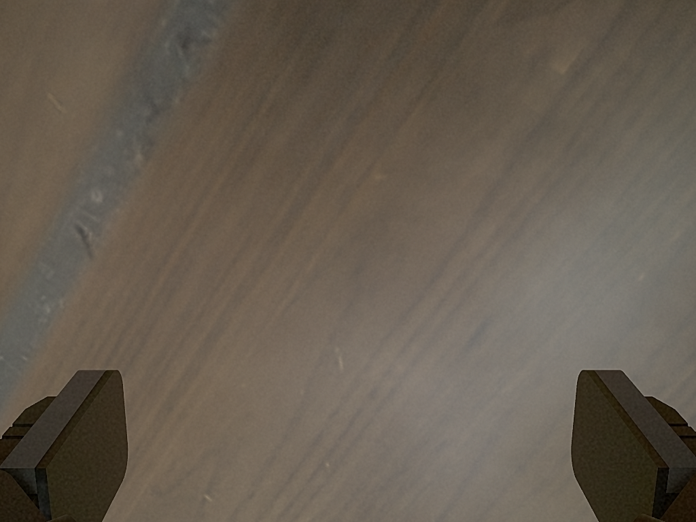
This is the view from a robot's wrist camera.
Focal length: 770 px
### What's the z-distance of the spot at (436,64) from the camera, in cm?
23.5 centimeters

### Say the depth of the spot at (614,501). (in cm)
12.5 centimeters

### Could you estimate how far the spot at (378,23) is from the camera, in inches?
9.3 inches

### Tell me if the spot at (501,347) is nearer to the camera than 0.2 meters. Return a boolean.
false

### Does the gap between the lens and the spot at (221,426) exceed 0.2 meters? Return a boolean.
true

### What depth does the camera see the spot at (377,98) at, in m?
0.242 meters

